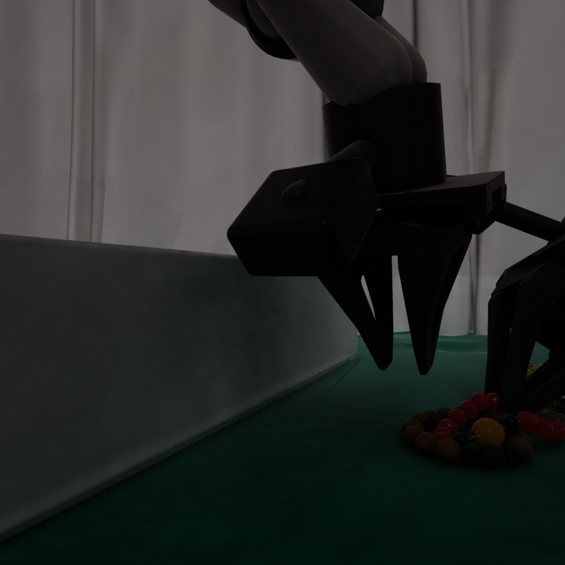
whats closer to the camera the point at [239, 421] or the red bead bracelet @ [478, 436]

the red bead bracelet @ [478, 436]

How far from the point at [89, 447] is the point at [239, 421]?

11.3 centimetres

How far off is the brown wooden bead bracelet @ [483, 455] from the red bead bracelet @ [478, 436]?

1.5 centimetres

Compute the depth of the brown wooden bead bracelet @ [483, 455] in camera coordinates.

20.4 centimetres

